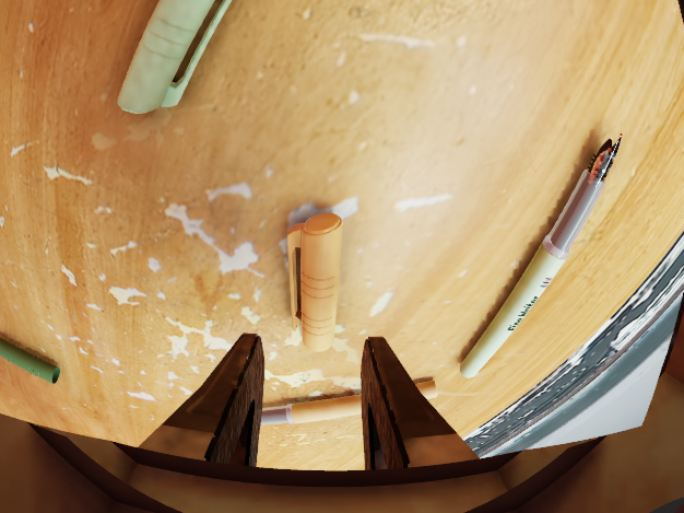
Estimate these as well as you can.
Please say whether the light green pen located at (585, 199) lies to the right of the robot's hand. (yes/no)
Yes
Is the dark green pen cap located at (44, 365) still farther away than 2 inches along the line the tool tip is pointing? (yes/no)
No
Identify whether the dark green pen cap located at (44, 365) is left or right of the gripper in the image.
left
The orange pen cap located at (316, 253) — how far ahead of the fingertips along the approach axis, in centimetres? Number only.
1.9
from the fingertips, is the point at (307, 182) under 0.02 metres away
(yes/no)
No
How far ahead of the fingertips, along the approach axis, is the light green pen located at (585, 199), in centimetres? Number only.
2.3
